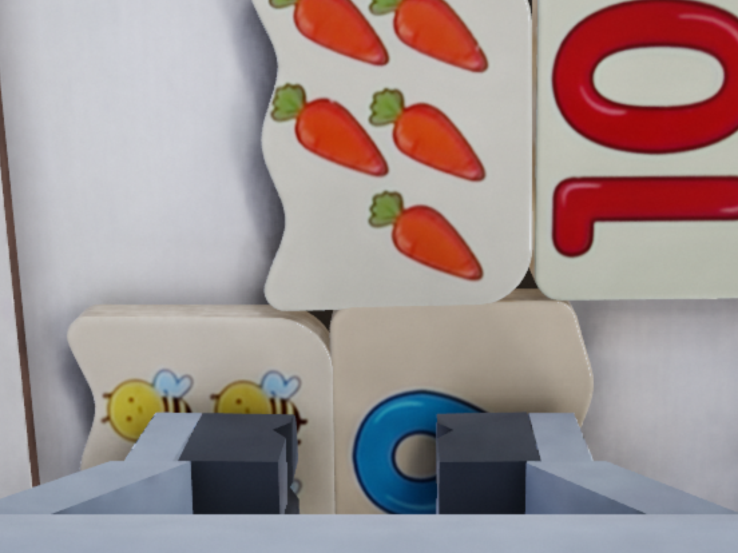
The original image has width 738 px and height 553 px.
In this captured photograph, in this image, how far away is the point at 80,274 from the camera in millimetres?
137

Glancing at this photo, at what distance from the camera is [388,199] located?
12.8 centimetres

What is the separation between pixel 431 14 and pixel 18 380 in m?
0.060

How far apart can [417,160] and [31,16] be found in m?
0.043

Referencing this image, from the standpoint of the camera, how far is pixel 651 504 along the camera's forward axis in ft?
0.331

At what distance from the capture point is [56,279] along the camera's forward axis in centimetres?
13.8

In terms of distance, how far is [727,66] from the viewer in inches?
4.87

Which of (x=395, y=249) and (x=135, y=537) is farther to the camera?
(x=395, y=249)

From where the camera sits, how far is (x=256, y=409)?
0.133 m

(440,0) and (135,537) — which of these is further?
(440,0)

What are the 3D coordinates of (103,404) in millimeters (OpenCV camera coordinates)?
(-28, 14, 133)

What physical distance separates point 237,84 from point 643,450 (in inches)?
2.41

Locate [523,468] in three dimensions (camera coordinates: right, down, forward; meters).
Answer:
(0.014, 0.018, 0.114)

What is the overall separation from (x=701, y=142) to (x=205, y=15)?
0.175 feet

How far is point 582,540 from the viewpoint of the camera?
2.95 inches

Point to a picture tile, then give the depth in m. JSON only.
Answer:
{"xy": [411, 187], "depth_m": 0.127}

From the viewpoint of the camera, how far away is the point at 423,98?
0.411ft
